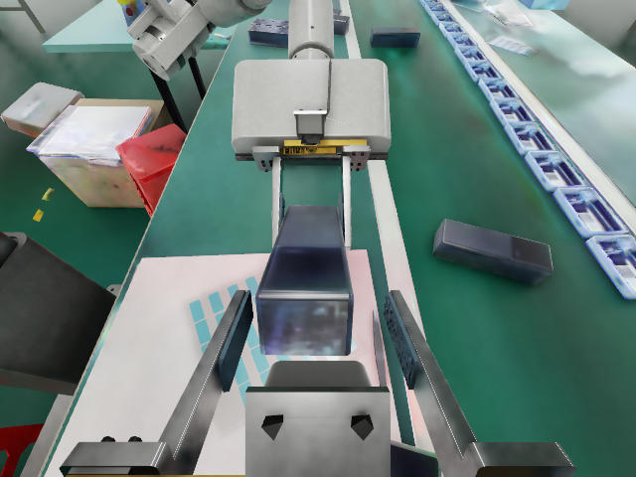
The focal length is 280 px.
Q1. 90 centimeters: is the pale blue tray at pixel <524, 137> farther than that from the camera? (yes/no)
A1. No

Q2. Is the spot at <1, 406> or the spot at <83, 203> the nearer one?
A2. spot at <1, 406>

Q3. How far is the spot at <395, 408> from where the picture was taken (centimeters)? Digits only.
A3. 33.4

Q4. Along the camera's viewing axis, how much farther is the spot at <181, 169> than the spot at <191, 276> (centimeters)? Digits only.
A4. 14.9

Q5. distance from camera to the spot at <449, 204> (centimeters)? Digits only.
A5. 54.5

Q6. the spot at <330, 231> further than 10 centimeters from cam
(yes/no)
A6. Yes

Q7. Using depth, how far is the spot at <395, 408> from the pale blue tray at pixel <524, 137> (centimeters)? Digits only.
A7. 69.0

